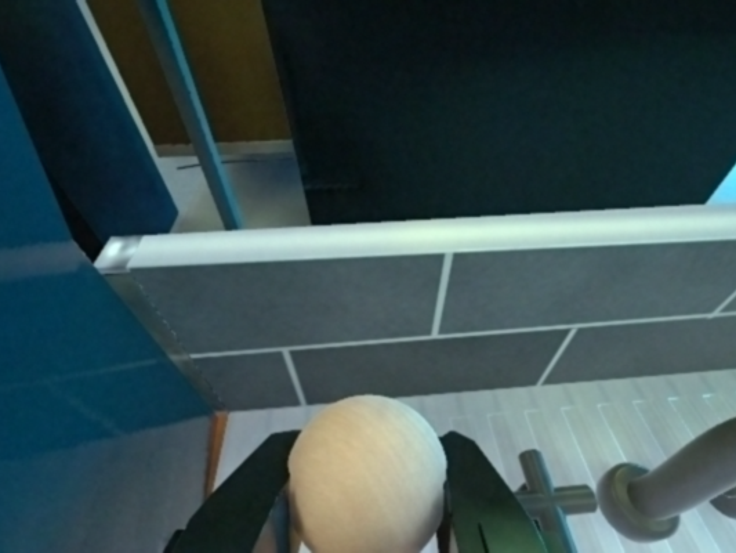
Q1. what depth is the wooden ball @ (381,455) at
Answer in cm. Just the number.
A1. 8

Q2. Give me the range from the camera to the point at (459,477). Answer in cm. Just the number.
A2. 9

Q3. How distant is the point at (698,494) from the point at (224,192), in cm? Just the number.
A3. 108

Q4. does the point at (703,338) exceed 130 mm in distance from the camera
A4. yes

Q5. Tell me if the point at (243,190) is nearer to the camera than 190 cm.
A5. yes

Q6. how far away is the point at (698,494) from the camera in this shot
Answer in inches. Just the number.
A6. 4

